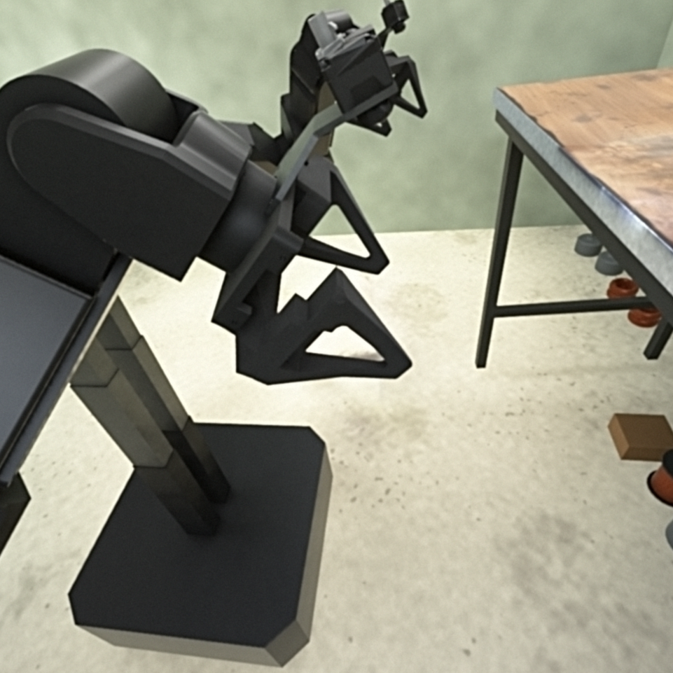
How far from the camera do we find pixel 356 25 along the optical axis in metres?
0.631

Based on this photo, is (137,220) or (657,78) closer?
(137,220)

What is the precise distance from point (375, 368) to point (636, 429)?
1575 mm

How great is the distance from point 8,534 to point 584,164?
867mm

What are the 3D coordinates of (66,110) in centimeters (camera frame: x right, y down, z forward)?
(-10.1, -8.5, 15.7)

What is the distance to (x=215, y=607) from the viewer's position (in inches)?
39.93

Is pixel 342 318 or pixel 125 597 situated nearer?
pixel 342 318

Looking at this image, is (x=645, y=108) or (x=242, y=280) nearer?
(x=242, y=280)

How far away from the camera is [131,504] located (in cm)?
124.5

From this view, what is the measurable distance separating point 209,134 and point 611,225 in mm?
645

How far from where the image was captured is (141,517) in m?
1.211

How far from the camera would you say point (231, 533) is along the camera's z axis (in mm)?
1144

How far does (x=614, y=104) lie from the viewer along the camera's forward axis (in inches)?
36.60

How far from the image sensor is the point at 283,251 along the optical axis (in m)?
0.178

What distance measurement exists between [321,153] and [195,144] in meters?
0.761

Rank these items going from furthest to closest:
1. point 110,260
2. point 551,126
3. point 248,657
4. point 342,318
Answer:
1. point 248,657
2. point 551,126
3. point 110,260
4. point 342,318

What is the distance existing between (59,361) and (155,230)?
83 millimetres

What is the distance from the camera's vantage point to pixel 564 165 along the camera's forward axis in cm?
76.2

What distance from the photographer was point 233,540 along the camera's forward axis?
1130 mm

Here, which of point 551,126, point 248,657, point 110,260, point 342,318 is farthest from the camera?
point 248,657

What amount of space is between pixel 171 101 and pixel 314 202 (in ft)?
0.286

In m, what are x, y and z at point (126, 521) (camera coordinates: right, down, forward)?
(-0.604, 0.532, 1.207)

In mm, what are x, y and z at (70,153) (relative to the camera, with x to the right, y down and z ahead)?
(-103, -71, 162)
